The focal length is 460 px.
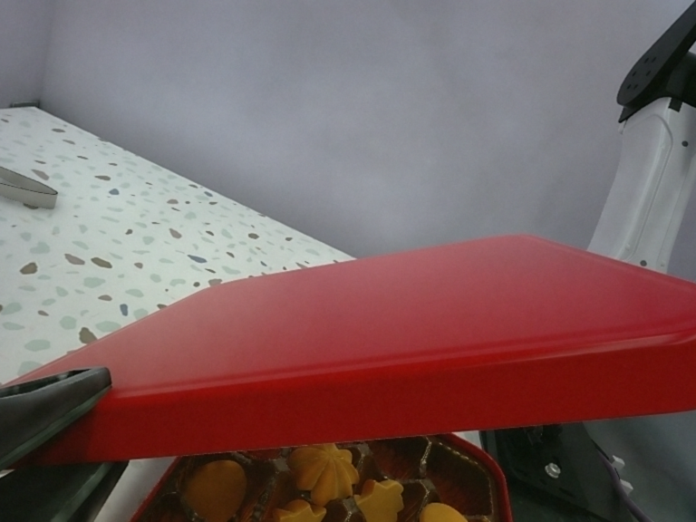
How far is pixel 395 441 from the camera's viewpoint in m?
0.326

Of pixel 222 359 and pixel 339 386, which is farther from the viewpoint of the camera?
pixel 222 359

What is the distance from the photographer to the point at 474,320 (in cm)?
11.0

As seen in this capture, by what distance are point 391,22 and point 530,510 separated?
58.7 centimetres

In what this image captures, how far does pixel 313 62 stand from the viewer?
66.0cm

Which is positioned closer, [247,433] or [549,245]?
[247,433]

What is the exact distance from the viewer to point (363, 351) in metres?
0.101

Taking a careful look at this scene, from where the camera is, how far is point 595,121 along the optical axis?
0.653 m

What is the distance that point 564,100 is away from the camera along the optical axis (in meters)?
0.647

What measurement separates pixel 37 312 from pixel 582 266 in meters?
0.354

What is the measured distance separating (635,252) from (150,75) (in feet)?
2.206

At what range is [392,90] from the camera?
0.663 m

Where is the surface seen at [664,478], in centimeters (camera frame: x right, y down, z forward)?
(32.9, 22.7, 51.3)

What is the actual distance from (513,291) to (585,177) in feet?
2.073

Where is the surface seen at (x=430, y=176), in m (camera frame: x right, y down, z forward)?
(0.121, -0.126, 0.701)

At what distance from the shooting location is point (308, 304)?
164mm

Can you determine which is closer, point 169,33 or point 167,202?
point 167,202
